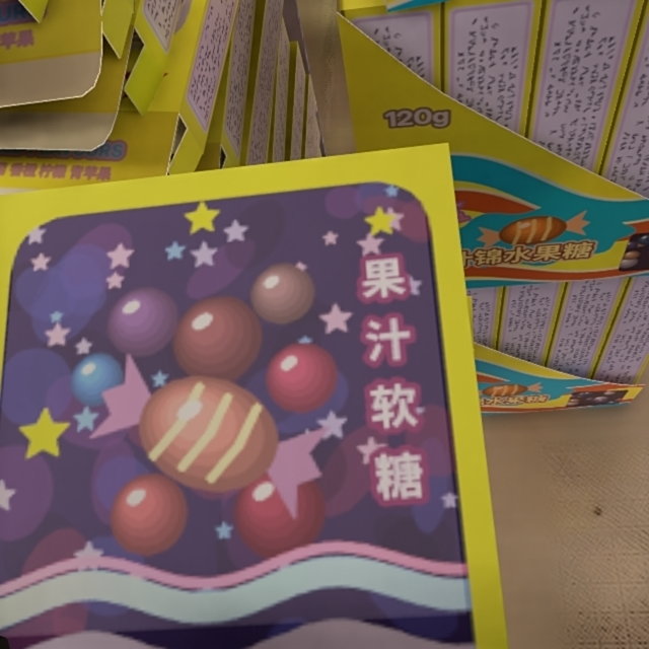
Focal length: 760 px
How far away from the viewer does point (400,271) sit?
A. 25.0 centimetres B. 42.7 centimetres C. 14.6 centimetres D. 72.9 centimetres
C

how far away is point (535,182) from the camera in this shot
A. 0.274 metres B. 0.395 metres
A

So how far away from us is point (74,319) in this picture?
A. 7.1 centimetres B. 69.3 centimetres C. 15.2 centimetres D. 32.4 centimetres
C

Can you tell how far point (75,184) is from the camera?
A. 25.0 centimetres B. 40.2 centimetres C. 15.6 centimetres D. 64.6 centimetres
A

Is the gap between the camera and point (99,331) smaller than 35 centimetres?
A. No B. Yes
B

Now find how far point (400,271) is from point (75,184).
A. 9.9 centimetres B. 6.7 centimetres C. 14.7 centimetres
C

